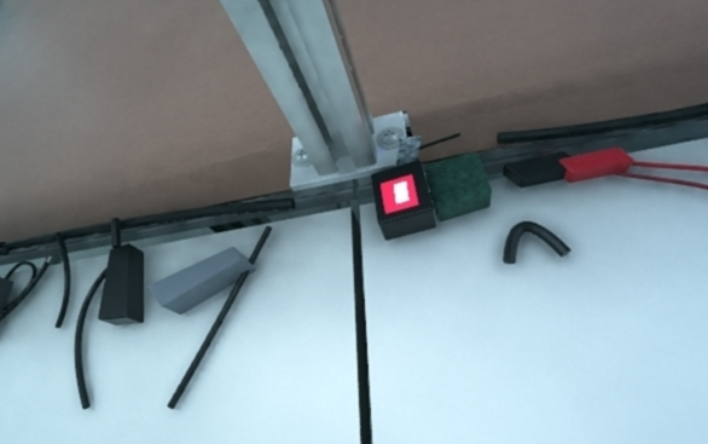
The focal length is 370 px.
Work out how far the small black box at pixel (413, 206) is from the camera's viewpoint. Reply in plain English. The z-distance from the camera to the small black box at pixel (413, 206) is 8.2 inches.
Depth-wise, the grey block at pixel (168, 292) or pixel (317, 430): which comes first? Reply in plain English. Measured from the camera, the closer of the grey block at pixel (168, 292) and pixel (317, 430) is pixel (317, 430).
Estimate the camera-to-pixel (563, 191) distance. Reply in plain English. The estimated depth of pixel (563, 191) from the camera is 8.5 inches.
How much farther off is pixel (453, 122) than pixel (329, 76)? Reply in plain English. The depth of pixel (453, 122) exceeds that of pixel (329, 76) by 2.6 inches.
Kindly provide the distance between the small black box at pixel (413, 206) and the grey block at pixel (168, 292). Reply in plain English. Between the small black box at pixel (413, 206) and the grey block at pixel (168, 292), the distance is 6.3 inches.
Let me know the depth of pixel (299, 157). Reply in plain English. The camera sees pixel (299, 157) at a depth of 9.9 inches.
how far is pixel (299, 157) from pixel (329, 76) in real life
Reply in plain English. The segment joining pixel (329, 76) and pixel (299, 157) has a length of 3.3 inches.
